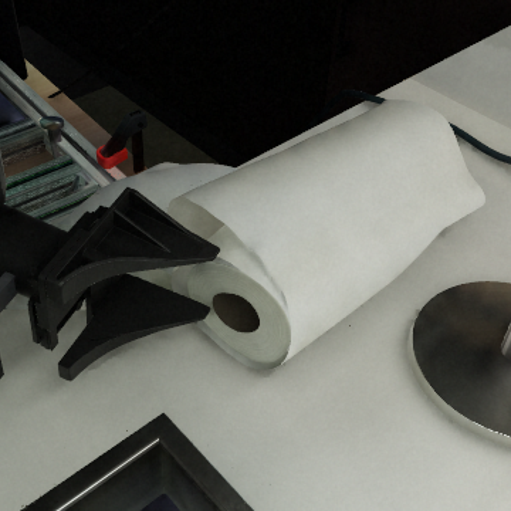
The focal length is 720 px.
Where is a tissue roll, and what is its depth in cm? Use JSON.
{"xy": [278, 270], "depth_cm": 53.5}
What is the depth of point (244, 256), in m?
0.548
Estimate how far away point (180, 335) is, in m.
0.624
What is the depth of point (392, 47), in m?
1.511
